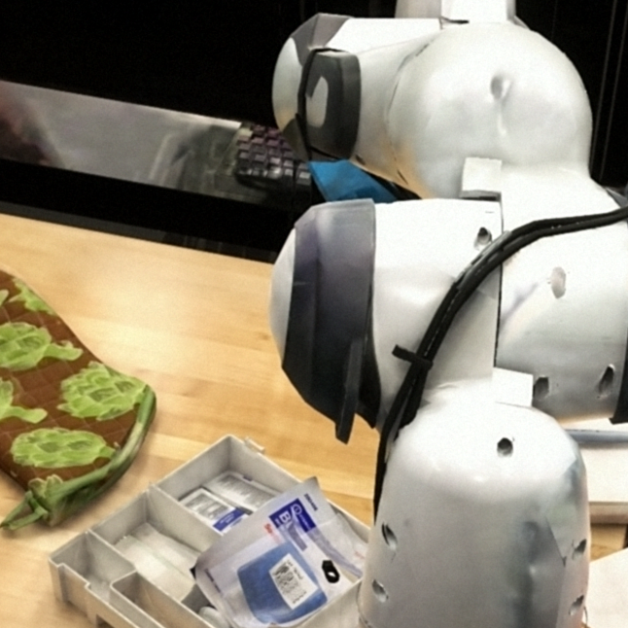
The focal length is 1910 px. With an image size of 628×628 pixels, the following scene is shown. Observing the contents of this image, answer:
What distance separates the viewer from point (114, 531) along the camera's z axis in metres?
1.51

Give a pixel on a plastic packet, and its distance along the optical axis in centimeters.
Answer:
[288, 556], 144.1 centimeters

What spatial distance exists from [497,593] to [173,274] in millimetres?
988

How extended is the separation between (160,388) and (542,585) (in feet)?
2.79

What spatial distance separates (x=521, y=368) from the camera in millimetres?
904

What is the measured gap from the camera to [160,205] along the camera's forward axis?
7.859 ft

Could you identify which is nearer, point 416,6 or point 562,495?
point 562,495

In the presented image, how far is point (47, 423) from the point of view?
63.33 inches

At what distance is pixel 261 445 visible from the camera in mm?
1630

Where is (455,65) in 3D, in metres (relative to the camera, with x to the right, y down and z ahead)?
(0.071, -0.125, 0.963)

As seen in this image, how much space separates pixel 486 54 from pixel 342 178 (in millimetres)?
465

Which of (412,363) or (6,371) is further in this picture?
(6,371)

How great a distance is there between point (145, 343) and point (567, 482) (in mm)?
906

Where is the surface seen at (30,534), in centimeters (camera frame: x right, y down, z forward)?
(-22.9, 17.8, 153.8)

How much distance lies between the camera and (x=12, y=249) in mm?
1836

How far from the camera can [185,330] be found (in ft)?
5.74

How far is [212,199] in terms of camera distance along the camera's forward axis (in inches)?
93.26

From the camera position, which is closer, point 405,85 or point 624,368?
point 624,368
